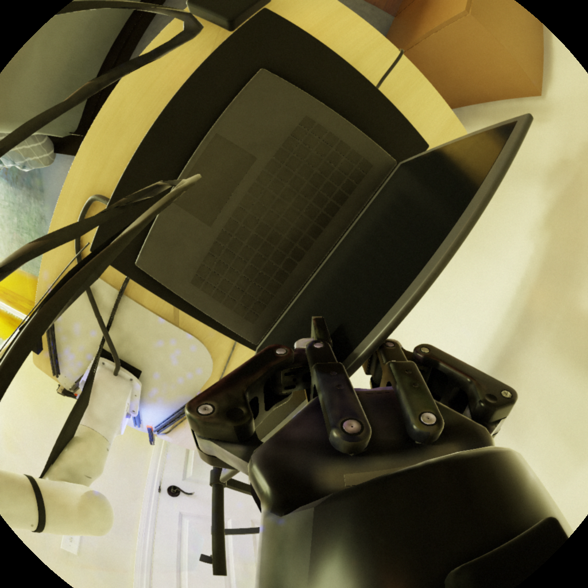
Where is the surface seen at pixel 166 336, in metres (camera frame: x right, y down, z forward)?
(-0.279, 0.093, 0.499)

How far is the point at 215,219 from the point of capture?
31.4cm

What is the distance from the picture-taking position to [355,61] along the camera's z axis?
323 millimetres

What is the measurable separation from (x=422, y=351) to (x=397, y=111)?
38.1cm

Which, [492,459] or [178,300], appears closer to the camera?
[492,459]

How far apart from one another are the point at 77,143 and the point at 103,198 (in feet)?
3.53

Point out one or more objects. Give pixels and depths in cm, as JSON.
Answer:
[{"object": "laptop", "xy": [270, 238], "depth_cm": 32.5}]

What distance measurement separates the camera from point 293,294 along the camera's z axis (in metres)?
0.35

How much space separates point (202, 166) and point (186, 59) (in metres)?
0.26

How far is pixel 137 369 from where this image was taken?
521 millimetres

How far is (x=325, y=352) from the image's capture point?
0.11 meters

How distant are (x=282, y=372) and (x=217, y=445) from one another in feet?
0.15

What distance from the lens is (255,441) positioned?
73 mm

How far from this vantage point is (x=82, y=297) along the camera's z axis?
0.42m

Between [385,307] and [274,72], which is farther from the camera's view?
[274,72]

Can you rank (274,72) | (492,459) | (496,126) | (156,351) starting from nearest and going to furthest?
(492,459) → (496,126) → (274,72) → (156,351)

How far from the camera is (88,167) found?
32.7 centimetres

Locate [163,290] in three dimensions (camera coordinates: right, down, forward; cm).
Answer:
(-21.0, -0.5, 37.1)
